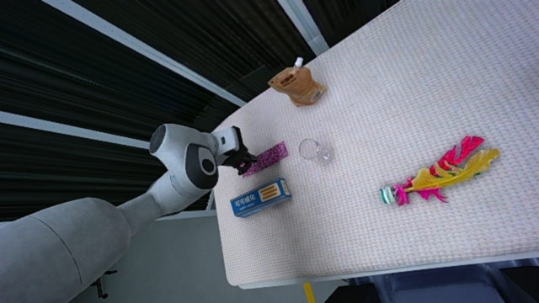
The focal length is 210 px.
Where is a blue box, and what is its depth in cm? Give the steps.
Position in the image: (258, 199)
Endpoints: (255, 188), (265, 209)
Size in pixels = sqrt((265 - 255)^2 + (209 - 188)^2) = 23 px
Actual size: about 7.3 cm
Distance from the camera = focal length * actual size / size in pixels = 210 * 7.3 / 23 = 66.7 cm
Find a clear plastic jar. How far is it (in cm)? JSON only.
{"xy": [308, 149], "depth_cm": 59.6}
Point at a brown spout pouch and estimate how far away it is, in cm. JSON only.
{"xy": [300, 81], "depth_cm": 55.9}
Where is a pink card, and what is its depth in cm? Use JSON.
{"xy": [267, 158], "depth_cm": 72.4}
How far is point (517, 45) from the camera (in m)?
0.42
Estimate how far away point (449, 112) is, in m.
0.47
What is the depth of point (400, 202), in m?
0.46
